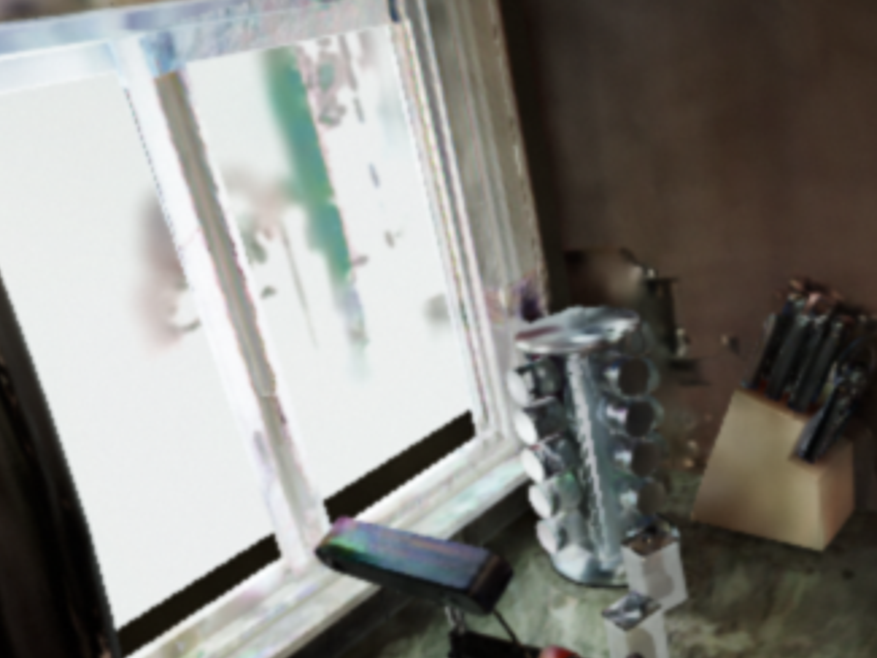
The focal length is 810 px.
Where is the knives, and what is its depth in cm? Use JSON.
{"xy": [813, 354], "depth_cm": 95.8}
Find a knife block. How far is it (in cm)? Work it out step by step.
Position in the image: (762, 497)
Edges: (715, 442), (852, 473)
Size in pixels = sqrt((852 - 715)^2 + (473 - 442)^2) = 140 px
Real size: about 17.8 cm
Distance from the camera = focal length * real size / size in pixels = 810 * 17.8 / 140 = 103.0 cm
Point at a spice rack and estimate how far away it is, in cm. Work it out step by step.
Position in the image: (570, 465)
Edges: (574, 307), (610, 587)
Size in pixels = sqrt((610 - 574)^2 + (587 - 307)^2) = 282 px
Real size: about 37.1 cm
Distance from the camera = focal length * real size / size in pixels = 810 * 37.1 / 282 = 106.6 cm
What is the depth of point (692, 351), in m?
1.207
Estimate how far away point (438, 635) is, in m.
1.067
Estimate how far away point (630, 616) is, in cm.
87.6
